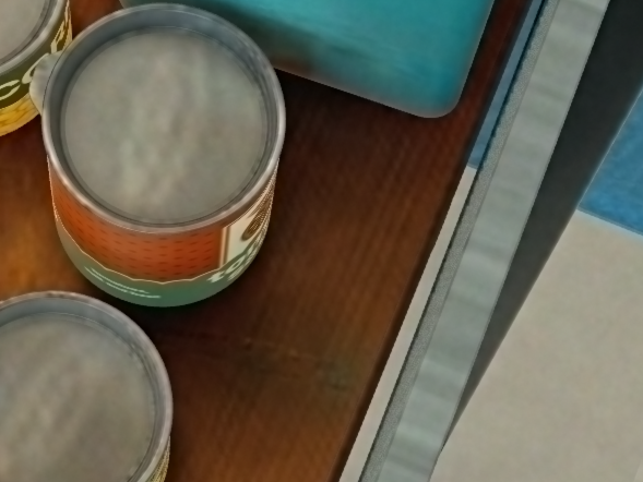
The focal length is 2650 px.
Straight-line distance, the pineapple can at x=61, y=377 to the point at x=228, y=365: 70 mm.
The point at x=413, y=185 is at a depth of 804 mm.
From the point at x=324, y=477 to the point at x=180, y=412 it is 47 mm.
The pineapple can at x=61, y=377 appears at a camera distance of 732 mm.
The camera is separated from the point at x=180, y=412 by 781 mm.
